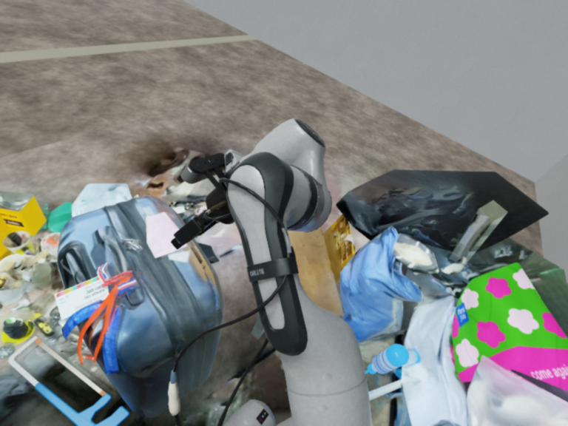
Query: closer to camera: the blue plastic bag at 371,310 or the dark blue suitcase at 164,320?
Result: The dark blue suitcase.
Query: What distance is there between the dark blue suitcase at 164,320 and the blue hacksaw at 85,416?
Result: Approx. 670 mm.
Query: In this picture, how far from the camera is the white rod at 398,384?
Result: Approx. 980 mm.
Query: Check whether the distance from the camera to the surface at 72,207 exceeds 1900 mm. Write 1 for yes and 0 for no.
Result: 0
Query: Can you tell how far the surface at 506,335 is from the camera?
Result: Approx. 838 mm.
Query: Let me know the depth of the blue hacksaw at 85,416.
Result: Approx. 878 mm.
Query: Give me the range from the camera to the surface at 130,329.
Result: Approx. 525 mm.
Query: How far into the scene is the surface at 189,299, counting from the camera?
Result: Approx. 594 mm.
